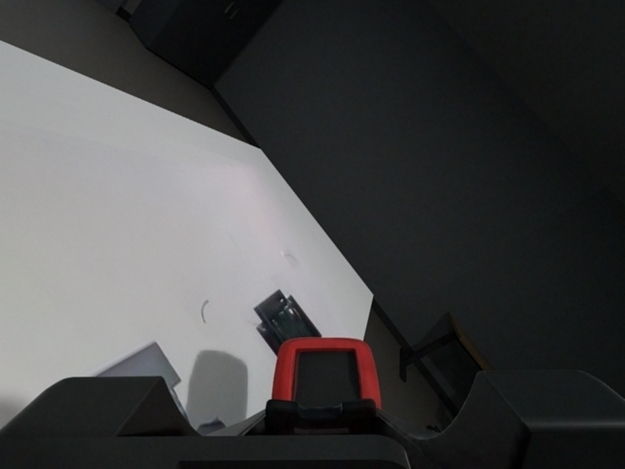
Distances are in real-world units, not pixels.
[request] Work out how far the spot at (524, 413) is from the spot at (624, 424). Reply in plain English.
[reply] The distance from the spot at (524, 413) to the spot at (624, 424) is 13 mm.
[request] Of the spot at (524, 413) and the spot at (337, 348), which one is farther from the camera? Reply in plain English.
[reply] Comparing the spot at (337, 348) with the spot at (524, 413), the object at greater depth is the spot at (337, 348).
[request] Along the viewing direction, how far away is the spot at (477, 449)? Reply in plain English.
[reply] The spot at (477, 449) appears at a camera distance of 48 mm.
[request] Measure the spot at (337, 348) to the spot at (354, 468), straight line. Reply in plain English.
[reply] A straight line from the spot at (337, 348) to the spot at (354, 468) would be 190 mm long.
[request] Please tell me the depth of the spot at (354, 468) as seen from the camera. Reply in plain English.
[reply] The spot at (354, 468) sits 33 mm from the camera.
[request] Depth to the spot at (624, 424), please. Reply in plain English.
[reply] Seen from the camera, the spot at (624, 424) lies at a depth of 37 mm.
